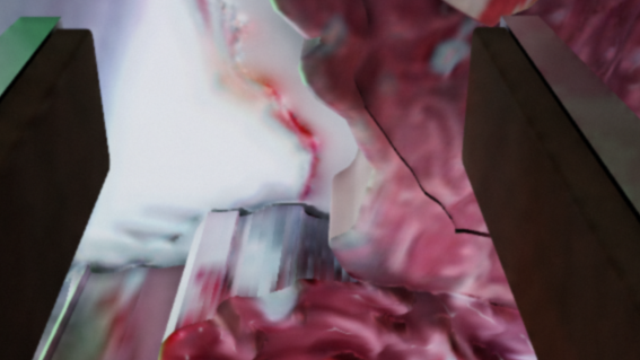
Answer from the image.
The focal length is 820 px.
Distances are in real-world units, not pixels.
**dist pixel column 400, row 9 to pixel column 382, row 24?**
0.4 cm

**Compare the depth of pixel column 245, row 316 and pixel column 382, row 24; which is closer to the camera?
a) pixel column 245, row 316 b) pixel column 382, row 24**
b

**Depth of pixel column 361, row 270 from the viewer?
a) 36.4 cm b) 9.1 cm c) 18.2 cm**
c

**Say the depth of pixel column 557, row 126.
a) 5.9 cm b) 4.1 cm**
a

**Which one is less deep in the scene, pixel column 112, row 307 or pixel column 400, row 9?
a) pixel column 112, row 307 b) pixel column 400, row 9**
b

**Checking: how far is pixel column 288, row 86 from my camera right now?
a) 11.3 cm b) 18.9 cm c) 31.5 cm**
b

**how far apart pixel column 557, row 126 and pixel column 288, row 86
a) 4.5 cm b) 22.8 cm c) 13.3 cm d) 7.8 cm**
c

